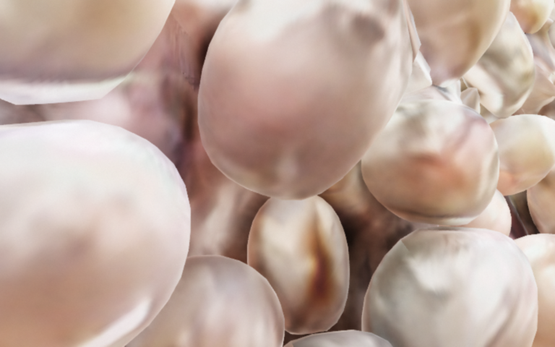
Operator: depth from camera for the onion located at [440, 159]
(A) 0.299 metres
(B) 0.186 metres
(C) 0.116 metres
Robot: A
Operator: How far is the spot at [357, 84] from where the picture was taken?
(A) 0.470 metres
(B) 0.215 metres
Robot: B
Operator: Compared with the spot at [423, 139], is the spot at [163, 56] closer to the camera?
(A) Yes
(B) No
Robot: A
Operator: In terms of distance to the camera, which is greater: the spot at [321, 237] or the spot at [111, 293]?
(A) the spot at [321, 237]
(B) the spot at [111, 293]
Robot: A
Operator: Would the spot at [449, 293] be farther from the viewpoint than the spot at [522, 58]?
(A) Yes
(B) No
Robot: B
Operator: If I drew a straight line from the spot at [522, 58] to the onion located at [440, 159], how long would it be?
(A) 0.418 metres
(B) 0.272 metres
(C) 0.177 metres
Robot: C
